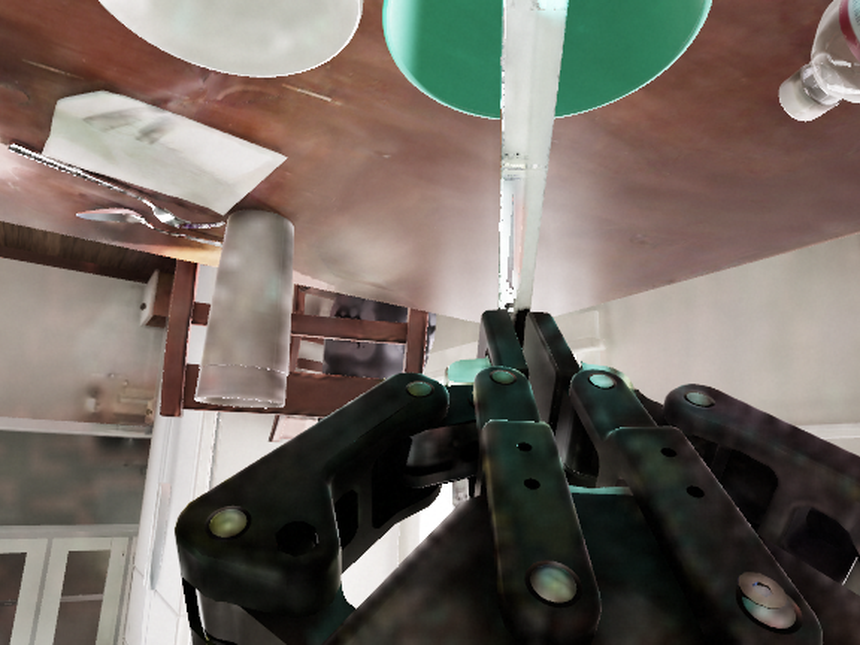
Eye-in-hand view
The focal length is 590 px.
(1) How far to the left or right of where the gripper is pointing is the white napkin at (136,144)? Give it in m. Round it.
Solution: Left 0.26 m.
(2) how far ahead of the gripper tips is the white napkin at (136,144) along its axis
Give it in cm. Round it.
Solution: 36 cm.
